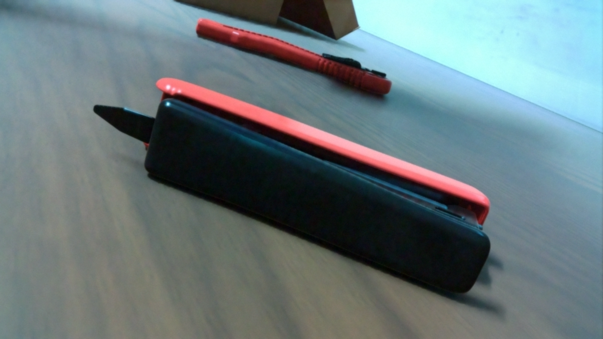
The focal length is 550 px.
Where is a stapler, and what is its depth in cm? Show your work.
Pixel: (372, 224)
Endpoints: (147, 115), (489, 250)
Span in pixels = sqrt((489 - 147)^2 + (250 - 115)^2) = 368 px
Actual span: about 9.1 cm
Distance from the camera = focal length * actual span / span in pixels = 550 * 9.1 / 368 = 13.6 cm
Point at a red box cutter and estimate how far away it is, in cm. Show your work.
Pixel: (299, 55)
Endpoints: (197, 21), (391, 85)
Span in pixels = sqrt((391 - 197)^2 + (85 - 21)^2) = 204 px
Actual span: about 14.7 cm
Distance from the camera = focal length * actual span / span in pixels = 550 * 14.7 / 204 = 39.6 cm
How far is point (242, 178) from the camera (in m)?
0.14
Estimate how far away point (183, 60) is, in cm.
30.2
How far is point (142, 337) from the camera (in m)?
0.09
